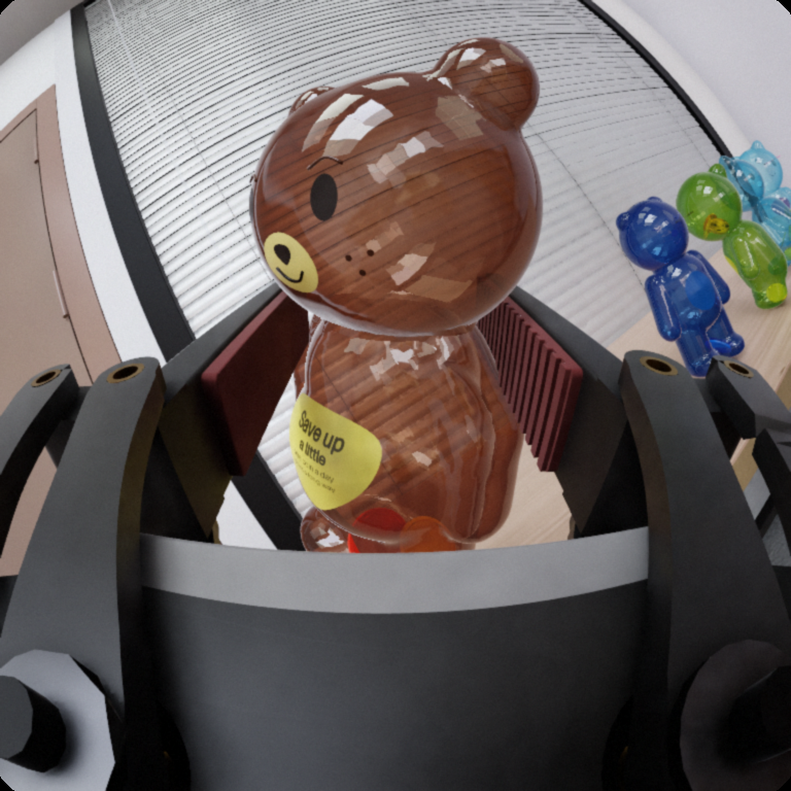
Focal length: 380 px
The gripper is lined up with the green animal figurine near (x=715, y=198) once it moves 31.7 centimeters right and 8.3 centimeters up.
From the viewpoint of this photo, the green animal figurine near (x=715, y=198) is 24.1 centimeters away.
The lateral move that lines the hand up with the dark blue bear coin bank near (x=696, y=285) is 25.2 centimeters right.
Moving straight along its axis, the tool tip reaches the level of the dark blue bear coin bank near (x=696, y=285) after 12.5 centimeters.
